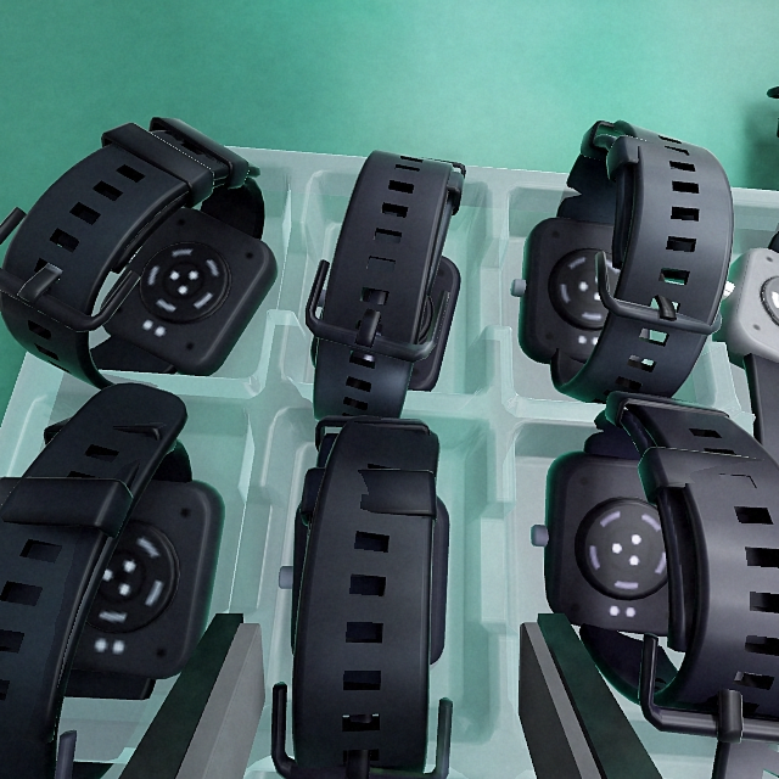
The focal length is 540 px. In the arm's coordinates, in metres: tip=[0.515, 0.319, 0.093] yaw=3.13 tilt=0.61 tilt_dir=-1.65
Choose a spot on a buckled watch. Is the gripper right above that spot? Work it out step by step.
Buckled watch: pixel (392, 505)
Spot straight below the gripper: (380, 640)
Offset right in the image ≈ 0.000 m
Offset up in the image ≈ 0.023 m
Image right, in the arm's axes = (cos(yaw), sin(yaw)) = (cos(3.13), sin(3.13)) = (-1.000, 0.012)
Image up, in the arm's axes = (-sin(yaw), cos(yaw)) = (-0.012, -1.000)
Move = offset right × image right + offset up × image up = 0.000 × (-1.000, 0.012) + 0.023 × (-0.012, -1.000) = (0.000, -0.023) m
Target = tip + move = (0.515, 0.319) + (0.000, -0.023) = (0.515, 0.296) m
Length of the move = √(0.000² + (-0.023)²) = 0.023 m
Lined up (within 0.02 m)? 0.023 ≥ 0.02, so no
